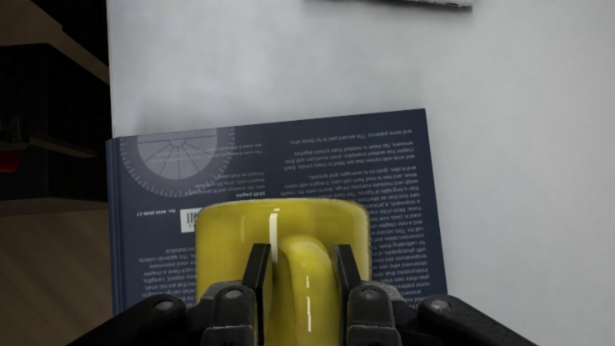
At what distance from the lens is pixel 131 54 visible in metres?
0.314

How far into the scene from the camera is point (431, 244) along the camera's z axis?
10.01 inches

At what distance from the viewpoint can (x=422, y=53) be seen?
315mm

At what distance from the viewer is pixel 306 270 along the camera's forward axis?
0.456ft

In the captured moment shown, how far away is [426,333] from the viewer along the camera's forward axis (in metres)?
0.109

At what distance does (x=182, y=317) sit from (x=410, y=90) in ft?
0.827

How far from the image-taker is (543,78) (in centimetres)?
31.4

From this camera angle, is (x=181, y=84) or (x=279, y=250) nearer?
(x=279, y=250)

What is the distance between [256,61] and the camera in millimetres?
314

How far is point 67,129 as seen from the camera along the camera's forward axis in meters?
0.609

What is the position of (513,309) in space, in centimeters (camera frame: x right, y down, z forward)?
(14.8, 9.8, 29.5)

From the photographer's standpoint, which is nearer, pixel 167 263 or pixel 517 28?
pixel 167 263

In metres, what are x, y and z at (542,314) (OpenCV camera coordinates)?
(0.168, 0.101, 0.295)

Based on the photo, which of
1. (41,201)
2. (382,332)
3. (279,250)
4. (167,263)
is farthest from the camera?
(41,201)

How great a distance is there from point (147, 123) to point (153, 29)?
0.074 m

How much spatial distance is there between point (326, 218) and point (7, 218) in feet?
3.686

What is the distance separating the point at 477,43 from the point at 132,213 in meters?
0.277

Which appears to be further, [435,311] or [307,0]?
[307,0]

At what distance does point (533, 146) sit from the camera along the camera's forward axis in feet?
1.011

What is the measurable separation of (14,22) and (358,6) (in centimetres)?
112.0

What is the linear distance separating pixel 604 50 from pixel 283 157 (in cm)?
26.2

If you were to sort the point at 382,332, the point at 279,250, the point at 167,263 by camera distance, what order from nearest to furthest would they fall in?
the point at 382,332 → the point at 279,250 → the point at 167,263

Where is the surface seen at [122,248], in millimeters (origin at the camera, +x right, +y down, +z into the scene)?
(-115, 47, 255)
